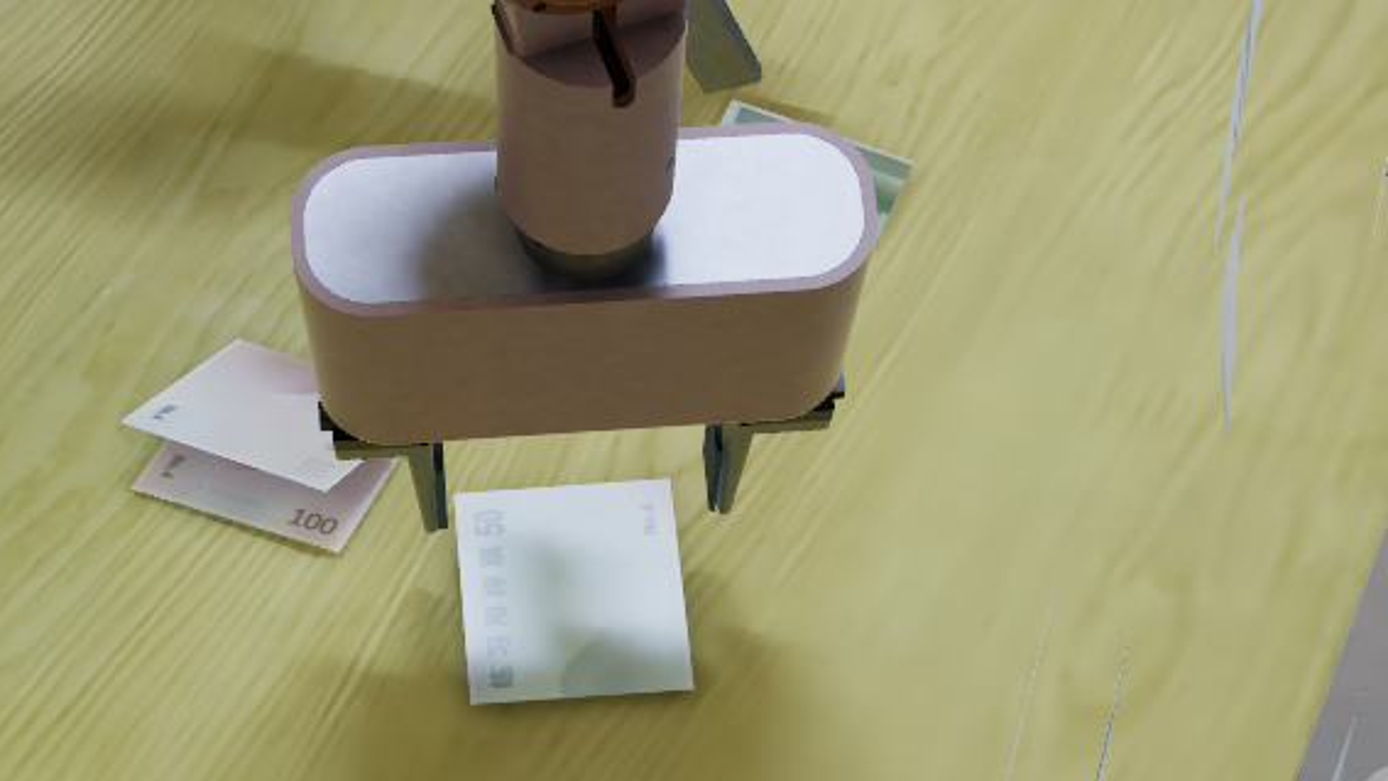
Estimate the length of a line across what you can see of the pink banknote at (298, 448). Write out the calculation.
True span: about 8.1 cm
Edge pixels: (147, 402), (389, 476)
Apparent span = sqrt((389 - 147)^2 + (476 - 402)^2) = 253 px
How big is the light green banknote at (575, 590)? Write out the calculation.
True span: about 6.8 cm
Edge pixels: (463, 599), (682, 583)
Apparent span = sqrt((682 - 463)^2 + (599 - 583)^2) = 220 px
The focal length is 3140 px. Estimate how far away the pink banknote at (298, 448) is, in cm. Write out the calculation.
Depth = focal length * true span / apparent span = 3140 * 8.1 / 253 = 100.5 cm
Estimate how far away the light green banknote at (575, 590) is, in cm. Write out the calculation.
Depth = focal length * true span / apparent span = 3140 * 6.8 / 220 = 97.1 cm
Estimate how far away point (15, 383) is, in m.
1.04
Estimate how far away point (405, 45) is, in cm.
116.5
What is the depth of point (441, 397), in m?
0.83
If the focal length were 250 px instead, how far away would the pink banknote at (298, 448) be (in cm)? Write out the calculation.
Depth = focal length * true span / apparent span = 250 * 8.1 / 253 = 8.0 cm
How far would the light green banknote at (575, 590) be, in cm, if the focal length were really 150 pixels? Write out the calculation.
Depth = focal length * true span / apparent span = 150 * 6.8 / 220 = 4.6 cm
